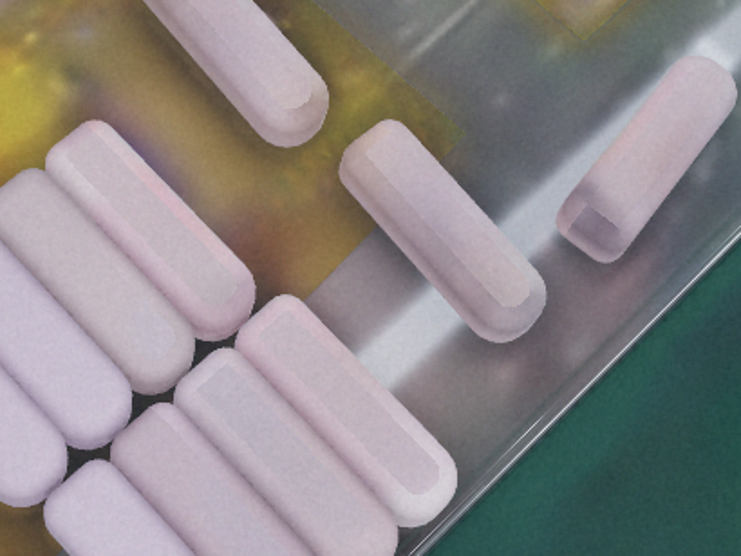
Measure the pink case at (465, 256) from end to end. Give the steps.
Physical size ≈ 9.6 cm
Edge pixels: (357, 138), (529, 327)
Size in pixels = √((529 - 357)² + (327 - 138)²) = 256 px
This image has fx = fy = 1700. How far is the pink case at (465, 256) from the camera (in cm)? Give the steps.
Depth = focal length · physical size / size in pixels = 1700 · 9.6 / 256 = 63.8 cm
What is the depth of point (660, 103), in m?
0.674
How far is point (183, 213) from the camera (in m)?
0.630
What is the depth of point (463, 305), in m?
0.638
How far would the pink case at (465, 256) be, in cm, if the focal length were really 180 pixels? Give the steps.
Depth = focal length · physical size / size in pixels = 180 · 9.6 / 256 = 6.8 cm
